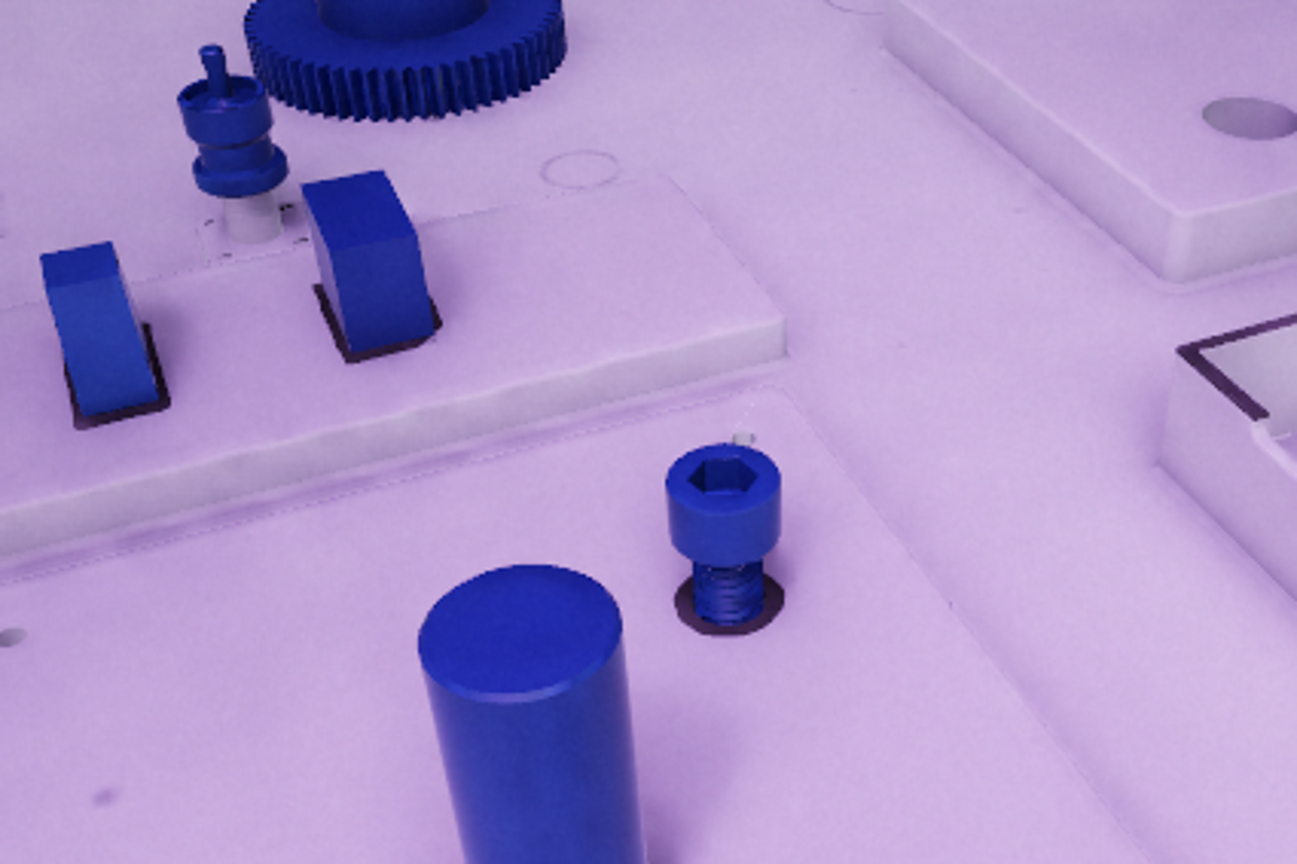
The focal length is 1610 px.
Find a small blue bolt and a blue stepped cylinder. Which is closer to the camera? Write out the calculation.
Small blue bolt: at (733, 480), depth ~ 18.3 cm
Blue stepped cylinder: at (239, 148), depth ~ 25.4 cm
Depths: 18.3 < 25.4
Closer: small blue bolt
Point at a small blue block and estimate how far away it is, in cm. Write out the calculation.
Location: (77, 273)
Edge pixels: (75, 247), (123, 408)
Apparent span = sqrt((123 - 75)**2 + (408 - 247)**2) = 168 px
Actual span ~ 2.2 cm
Distance = focal length * actual span / apparent span = 1610 * 2.2 / 168 = 21.1 cm
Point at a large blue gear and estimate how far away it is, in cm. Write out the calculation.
Location: (379, 38)
Edge pixels: (241, 24), (564, 24)
Apparent span = 564 - 241 = 323 px
Actual span ~ 6.3 cm
Distance = focal length * actual span / apparent span = 1610 * 6.3 / 323 = 31.4 cm
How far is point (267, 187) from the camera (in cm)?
25.8
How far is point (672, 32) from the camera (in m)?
0.340
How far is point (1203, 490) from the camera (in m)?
0.215
